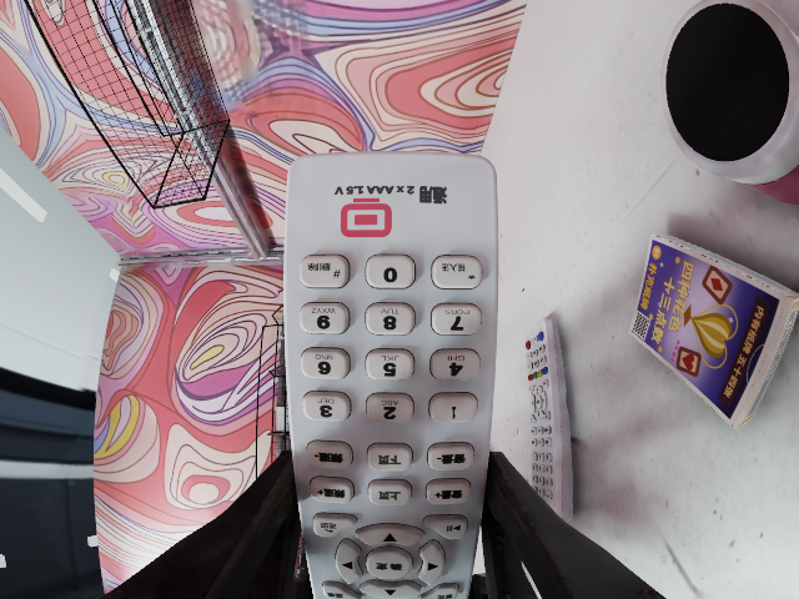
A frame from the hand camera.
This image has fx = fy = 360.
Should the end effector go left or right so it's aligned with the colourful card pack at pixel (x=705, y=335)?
Right

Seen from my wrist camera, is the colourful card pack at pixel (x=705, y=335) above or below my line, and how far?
23 mm up

